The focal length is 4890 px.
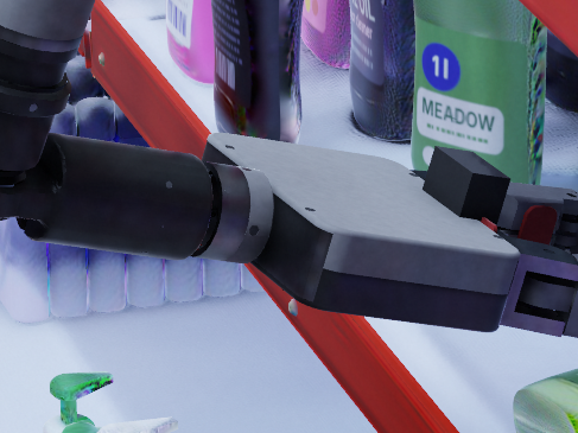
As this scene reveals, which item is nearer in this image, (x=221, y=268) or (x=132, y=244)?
(x=132, y=244)

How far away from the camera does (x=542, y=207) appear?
8.094 feet

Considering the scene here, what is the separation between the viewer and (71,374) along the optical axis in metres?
2.977

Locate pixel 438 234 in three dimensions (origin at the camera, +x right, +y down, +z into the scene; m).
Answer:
(0.071, 0.008, 2.329)

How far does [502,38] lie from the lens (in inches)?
105.75

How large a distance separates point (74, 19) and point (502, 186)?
267mm

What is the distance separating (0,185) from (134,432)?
1.863 ft

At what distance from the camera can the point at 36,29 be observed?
2.213 meters

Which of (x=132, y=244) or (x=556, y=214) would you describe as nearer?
(x=132, y=244)

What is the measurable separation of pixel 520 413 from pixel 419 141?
0.310 meters

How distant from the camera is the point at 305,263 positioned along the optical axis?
2.296 m

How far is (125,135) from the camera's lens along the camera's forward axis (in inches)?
134.01

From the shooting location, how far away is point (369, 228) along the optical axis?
2.303m

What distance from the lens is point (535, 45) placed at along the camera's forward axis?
269.3 cm

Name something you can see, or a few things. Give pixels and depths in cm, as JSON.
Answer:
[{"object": "black bottle", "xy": [255, 87], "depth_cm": 280.7}]

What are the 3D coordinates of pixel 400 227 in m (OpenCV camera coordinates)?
(0.053, 0.005, 2.322)

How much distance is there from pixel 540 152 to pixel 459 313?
1.343 feet

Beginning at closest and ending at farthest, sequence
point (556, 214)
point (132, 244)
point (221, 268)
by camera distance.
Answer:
point (132, 244)
point (556, 214)
point (221, 268)
